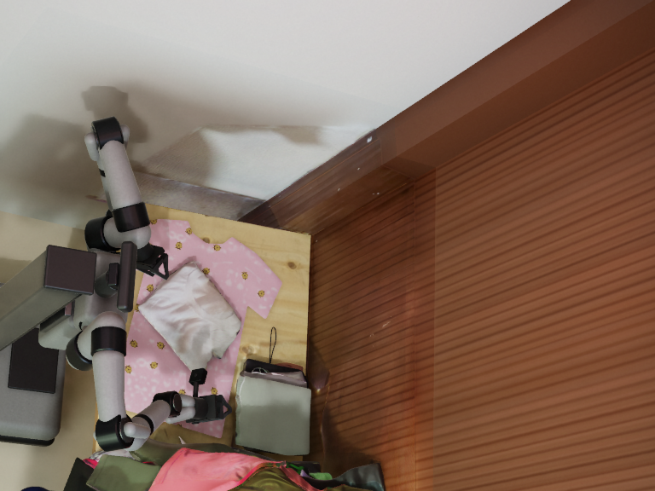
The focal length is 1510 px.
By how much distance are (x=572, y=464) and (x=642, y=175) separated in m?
0.648

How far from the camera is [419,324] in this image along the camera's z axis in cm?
399.9

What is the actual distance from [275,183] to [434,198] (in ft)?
2.290

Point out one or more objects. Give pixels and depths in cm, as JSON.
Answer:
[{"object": "folded cloth", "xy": [286, 408], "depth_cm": 435.9}]

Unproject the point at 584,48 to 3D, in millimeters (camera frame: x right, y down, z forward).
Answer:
(567, -435, 3336)

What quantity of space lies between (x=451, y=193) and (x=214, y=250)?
33.30 inches

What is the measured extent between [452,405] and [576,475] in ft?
1.819

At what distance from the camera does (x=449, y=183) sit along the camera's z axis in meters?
3.984

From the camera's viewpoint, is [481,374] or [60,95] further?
[60,95]

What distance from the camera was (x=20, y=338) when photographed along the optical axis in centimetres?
469.4

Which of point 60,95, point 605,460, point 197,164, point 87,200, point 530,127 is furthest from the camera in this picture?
point 87,200

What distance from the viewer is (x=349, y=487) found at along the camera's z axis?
401.6cm

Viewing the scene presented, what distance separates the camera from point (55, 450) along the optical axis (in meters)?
4.875

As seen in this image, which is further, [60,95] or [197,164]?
[197,164]

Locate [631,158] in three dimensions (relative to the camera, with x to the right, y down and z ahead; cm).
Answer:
(66.4, -19.1, 330.9)

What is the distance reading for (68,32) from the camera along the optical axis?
371.3 centimetres

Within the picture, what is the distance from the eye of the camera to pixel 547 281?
3514mm

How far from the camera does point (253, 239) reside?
454.9 cm
